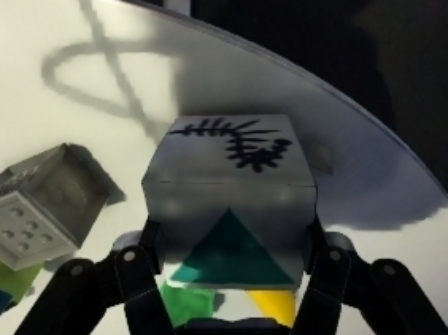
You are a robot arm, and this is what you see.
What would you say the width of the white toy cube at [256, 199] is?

7.5 cm

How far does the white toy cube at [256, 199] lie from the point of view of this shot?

12.1 cm

